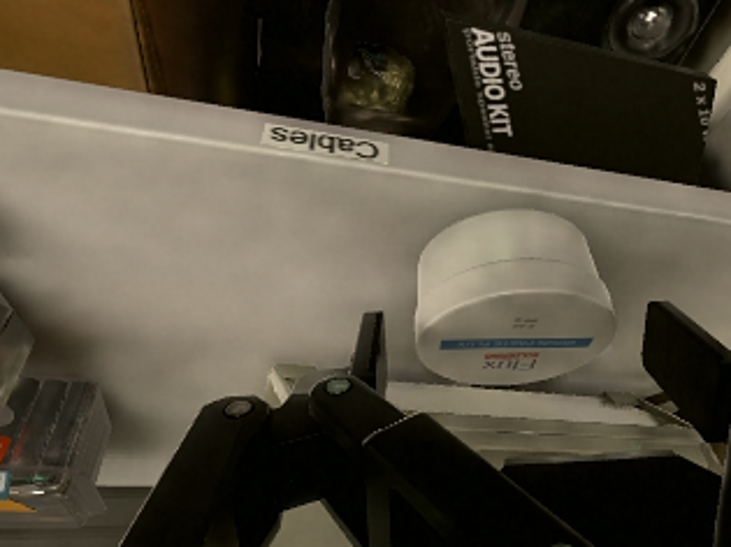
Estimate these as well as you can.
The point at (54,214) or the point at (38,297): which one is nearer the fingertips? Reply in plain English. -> My pick is the point at (54,214).
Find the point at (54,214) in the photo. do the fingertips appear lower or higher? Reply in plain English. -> In the photo, the fingertips appear lower than the point at (54,214).
